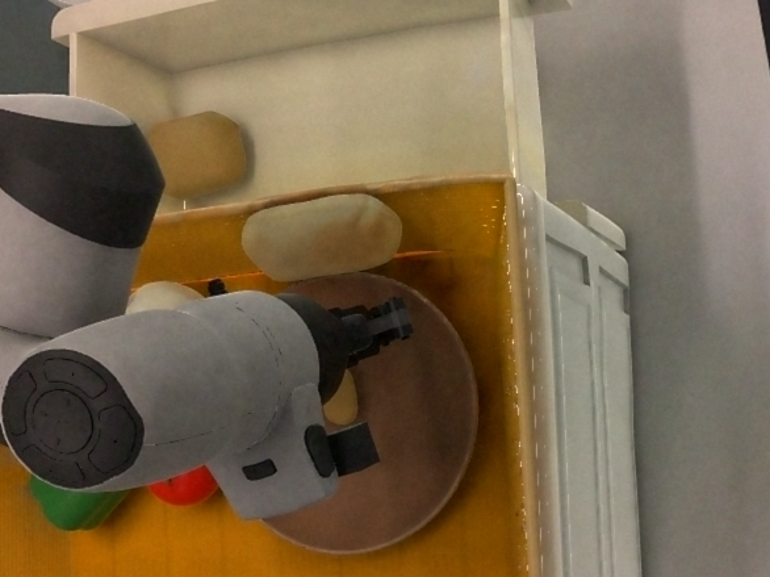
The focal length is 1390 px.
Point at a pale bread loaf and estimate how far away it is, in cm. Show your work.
Location: (277, 242)
Edge pixels: (243, 249), (401, 224)
Size in pixels = sqrt((401 - 243)^2 + (249 - 224)^2) = 160 px
Actual size ≈ 11.3 cm
Distance = focal length * actual size / size in pixels = 1390 * 11.3 / 160 = 98.2 cm
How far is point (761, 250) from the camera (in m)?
1.23
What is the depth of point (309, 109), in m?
1.21
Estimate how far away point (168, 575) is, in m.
1.04
